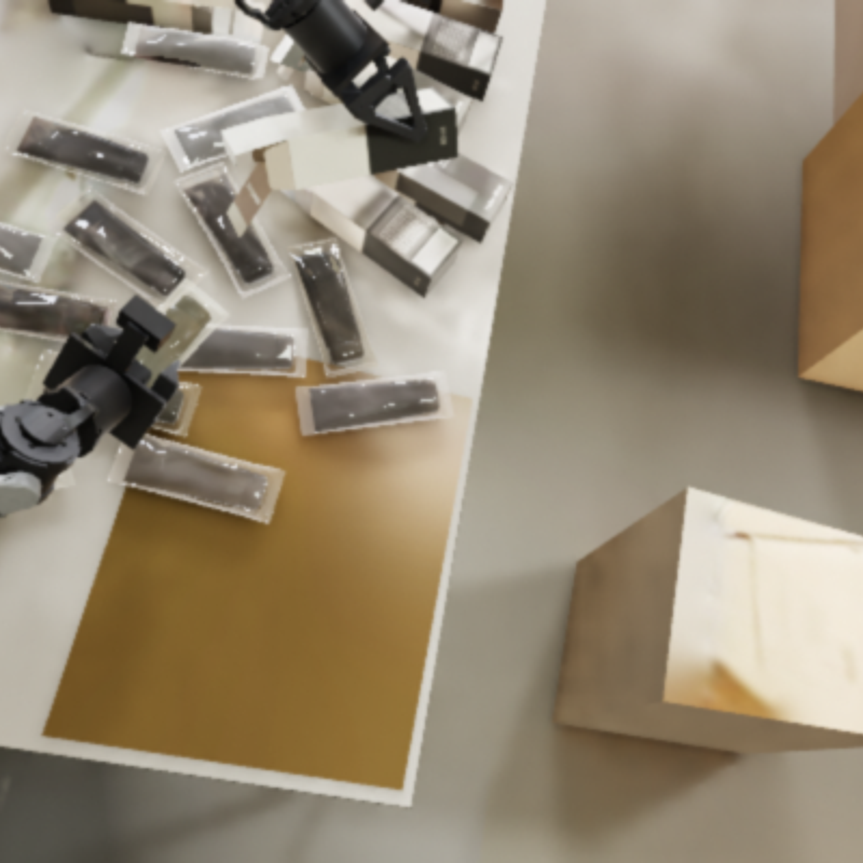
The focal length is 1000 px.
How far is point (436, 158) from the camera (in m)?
0.968
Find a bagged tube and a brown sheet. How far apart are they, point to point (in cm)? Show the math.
Bagged tube: at (147, 458), depth ~ 101.3 cm
Brown sheet: at (303, 598), depth ~ 101.3 cm
Difference in the image plane ~ 21.3 cm
Depth difference = 101.3 - 101.3 = 0.0 cm
Straight-line distance = sqrt(difference in the image plane**2 + depth difference**2) = sqrt(21.3**2 + 0.0**2) = 21.3 cm
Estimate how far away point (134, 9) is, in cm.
117.2
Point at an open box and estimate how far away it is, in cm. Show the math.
Location: (413, 255)
Edges: (353, 245), (394, 189)
Apparent span = sqrt((394 - 353)**2 + (245 - 189)**2) = 69 px
Physical span ~ 7.8 cm
Distance from the camera = focal length * physical span / apparent span = 1000 * 7.8 / 69 = 113.0 cm
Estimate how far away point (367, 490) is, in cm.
106.2
